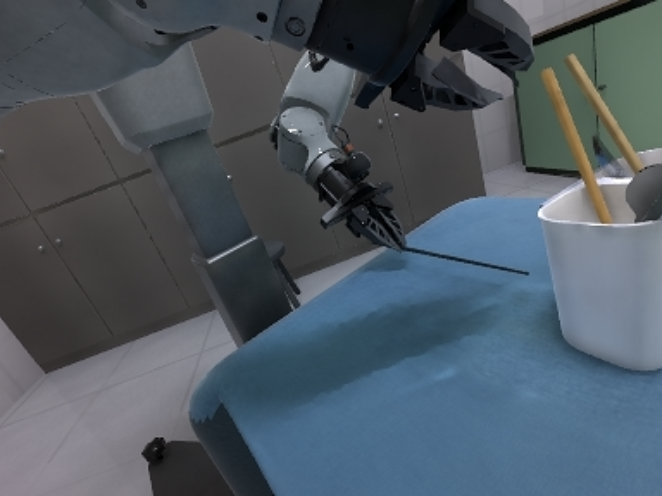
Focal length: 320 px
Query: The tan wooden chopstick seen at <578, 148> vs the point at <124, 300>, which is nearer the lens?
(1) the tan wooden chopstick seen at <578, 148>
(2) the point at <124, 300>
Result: (1) the tan wooden chopstick seen at <578, 148>
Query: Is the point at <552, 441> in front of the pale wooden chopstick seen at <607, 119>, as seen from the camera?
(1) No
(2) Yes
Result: (2) Yes
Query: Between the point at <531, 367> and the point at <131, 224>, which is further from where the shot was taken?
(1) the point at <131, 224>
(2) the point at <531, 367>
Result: (1) the point at <131, 224>
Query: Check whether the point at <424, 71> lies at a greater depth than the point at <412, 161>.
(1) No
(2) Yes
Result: (1) No
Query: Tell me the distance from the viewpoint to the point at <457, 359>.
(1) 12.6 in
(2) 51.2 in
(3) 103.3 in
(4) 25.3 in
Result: (1) 12.6 in
